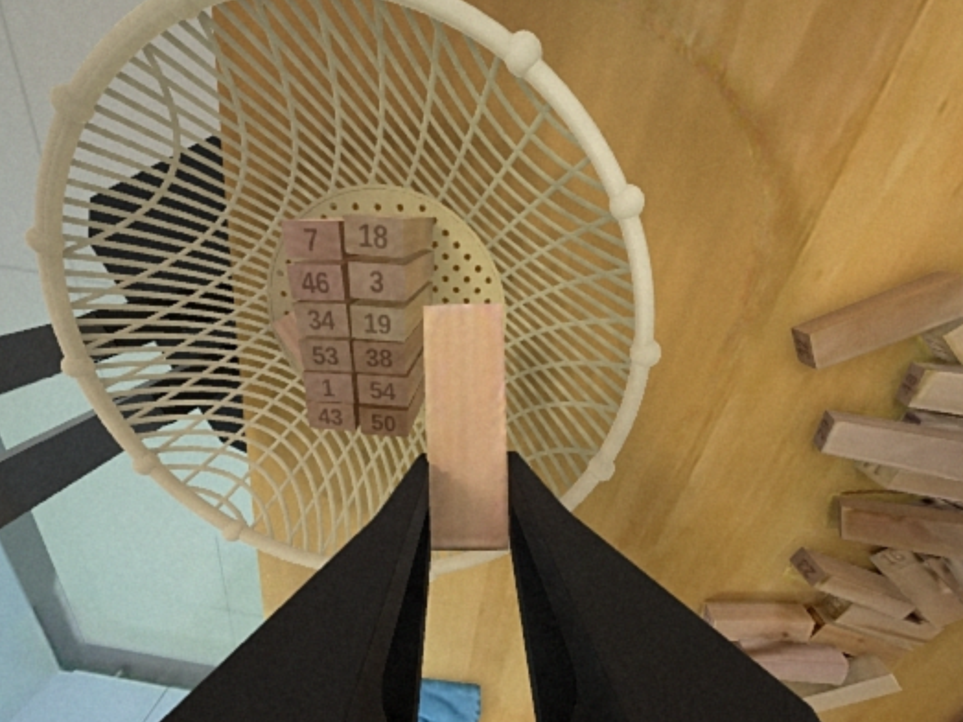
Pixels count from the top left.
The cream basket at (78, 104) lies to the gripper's left.
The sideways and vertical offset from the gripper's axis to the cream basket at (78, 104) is 0.13 m to the left and 0.09 m up.
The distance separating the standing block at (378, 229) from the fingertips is 0.09 m.
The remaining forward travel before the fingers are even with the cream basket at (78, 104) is 0.07 m.
